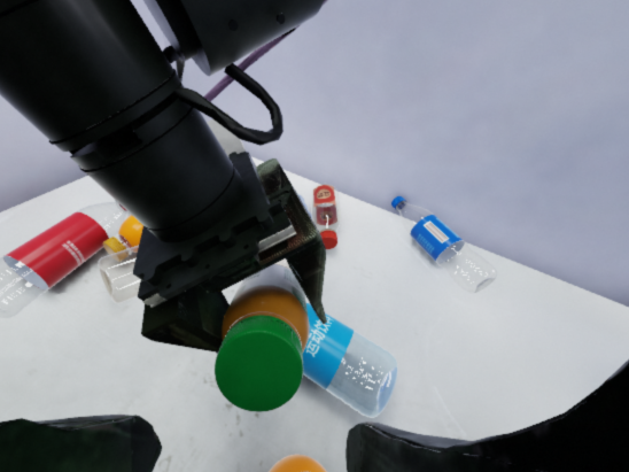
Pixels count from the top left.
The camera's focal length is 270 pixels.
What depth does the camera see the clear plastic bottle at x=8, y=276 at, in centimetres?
29.1 cm
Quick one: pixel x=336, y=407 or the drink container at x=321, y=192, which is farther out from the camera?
the drink container at x=321, y=192
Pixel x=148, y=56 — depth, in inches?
3.5 in
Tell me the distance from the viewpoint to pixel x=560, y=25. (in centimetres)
37.8 cm
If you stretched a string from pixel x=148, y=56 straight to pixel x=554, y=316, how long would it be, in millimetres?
671 mm
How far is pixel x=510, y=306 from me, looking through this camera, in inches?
20.2 in
